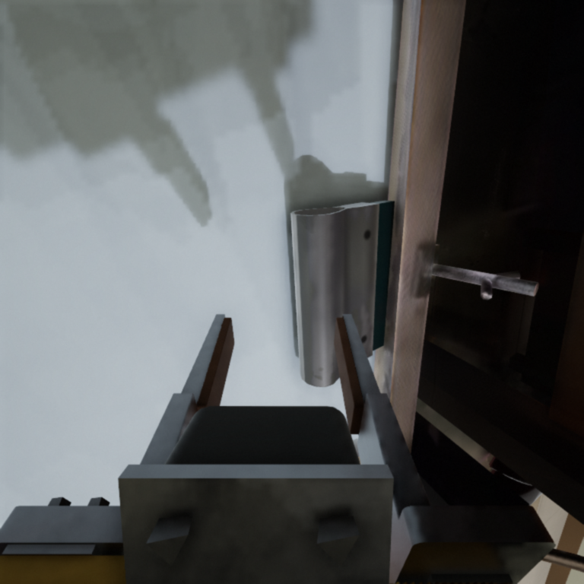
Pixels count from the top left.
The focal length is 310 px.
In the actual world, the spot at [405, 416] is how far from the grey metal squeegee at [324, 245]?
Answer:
17.9 centimetres
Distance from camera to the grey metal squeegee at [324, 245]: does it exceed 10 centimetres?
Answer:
Yes
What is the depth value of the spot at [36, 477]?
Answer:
17.3 centimetres
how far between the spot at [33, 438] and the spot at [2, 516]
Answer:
5.1 centimetres
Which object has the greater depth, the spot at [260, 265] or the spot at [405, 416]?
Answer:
The spot at [405, 416]
